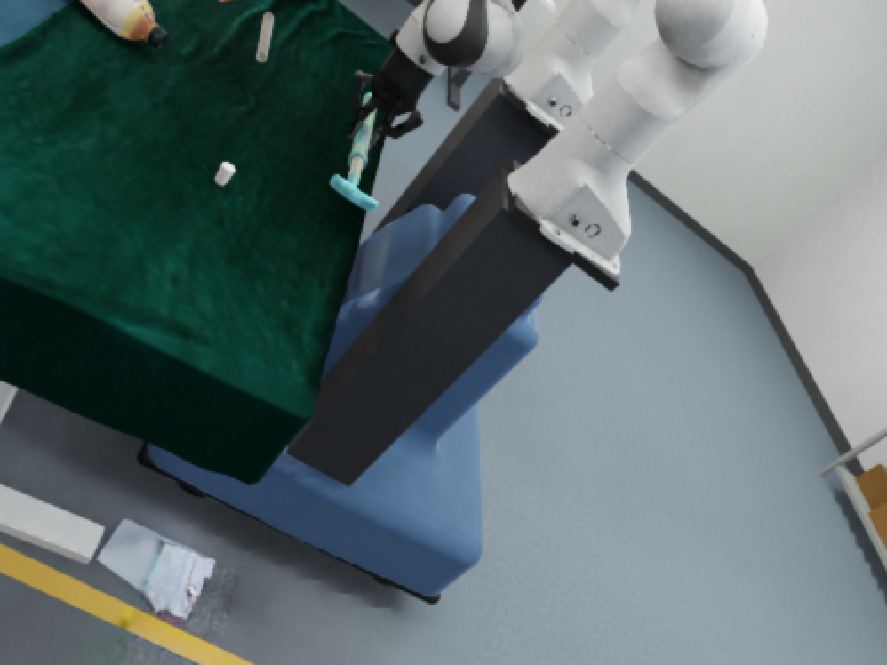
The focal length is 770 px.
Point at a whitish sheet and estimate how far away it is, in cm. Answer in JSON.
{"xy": [148, 560], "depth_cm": 140.1}
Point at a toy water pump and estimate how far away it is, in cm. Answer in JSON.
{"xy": [365, 201], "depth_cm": 114.5}
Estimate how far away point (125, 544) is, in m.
1.40
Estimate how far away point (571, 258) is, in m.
1.13
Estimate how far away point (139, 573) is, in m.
1.39
